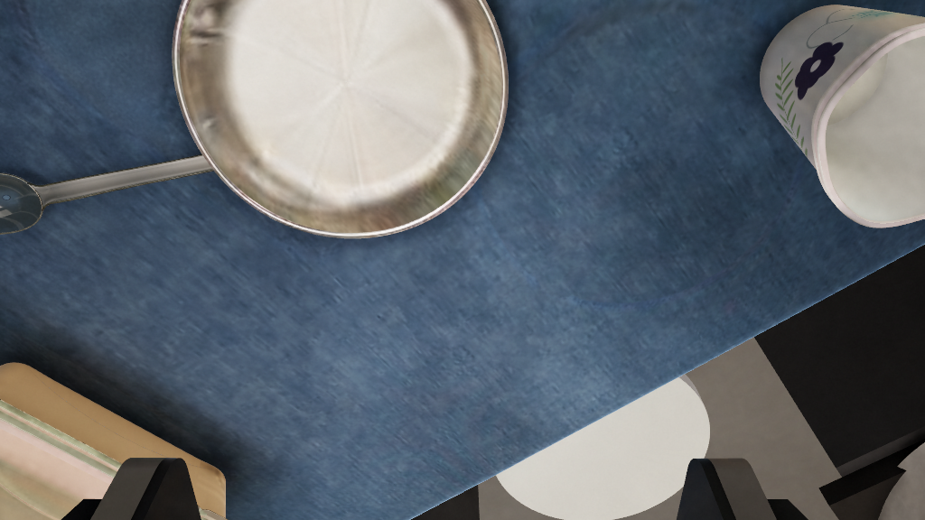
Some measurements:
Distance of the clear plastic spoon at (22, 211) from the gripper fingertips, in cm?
~31.1 centimeters
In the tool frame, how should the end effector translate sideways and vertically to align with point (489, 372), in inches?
0.7 inches right, then 6.5 inches down
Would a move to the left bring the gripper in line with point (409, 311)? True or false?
True
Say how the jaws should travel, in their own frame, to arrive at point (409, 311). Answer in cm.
2.4 centimeters left, then 12.4 centimeters down, then 23.2 centimeters forward
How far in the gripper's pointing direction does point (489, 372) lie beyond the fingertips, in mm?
~232 millimeters
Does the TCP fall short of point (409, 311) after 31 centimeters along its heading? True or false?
False
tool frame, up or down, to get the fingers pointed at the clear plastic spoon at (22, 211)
Down
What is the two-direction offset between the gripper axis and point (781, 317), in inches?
6.7 inches right, then 5.1 inches down
